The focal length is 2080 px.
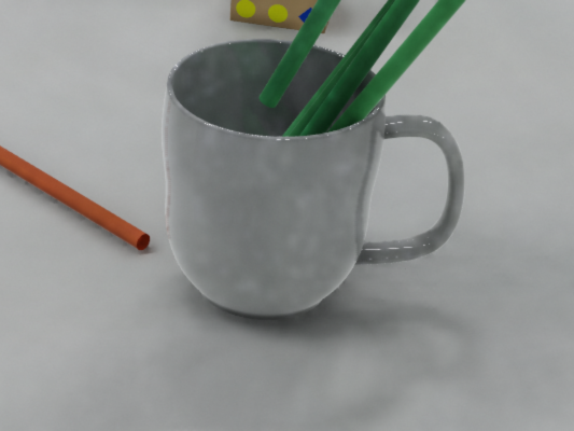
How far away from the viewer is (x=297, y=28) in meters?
1.14

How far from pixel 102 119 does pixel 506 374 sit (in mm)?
275

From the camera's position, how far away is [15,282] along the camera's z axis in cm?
90.2

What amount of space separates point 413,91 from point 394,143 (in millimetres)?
61

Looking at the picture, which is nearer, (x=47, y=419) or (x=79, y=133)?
(x=47, y=419)

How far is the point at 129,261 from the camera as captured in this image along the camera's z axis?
924mm

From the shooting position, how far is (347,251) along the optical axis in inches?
34.38

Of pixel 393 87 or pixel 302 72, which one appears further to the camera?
pixel 393 87

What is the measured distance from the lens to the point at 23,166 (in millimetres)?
976

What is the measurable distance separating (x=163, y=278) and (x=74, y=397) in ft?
0.32

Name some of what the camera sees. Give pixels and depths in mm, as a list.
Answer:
- green straw (291, 57): 850 mm
- orange straw (91, 211): 946 mm

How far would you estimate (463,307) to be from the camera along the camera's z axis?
0.91 m

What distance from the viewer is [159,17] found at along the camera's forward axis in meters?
1.14

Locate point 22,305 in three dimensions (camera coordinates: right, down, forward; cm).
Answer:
(-11.3, 3.8, 88.7)

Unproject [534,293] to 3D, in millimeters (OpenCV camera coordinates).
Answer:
(110, 35, 924)

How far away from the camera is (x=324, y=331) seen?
88.6cm

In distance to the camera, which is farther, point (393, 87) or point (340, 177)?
point (393, 87)

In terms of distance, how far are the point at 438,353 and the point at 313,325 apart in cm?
5.5
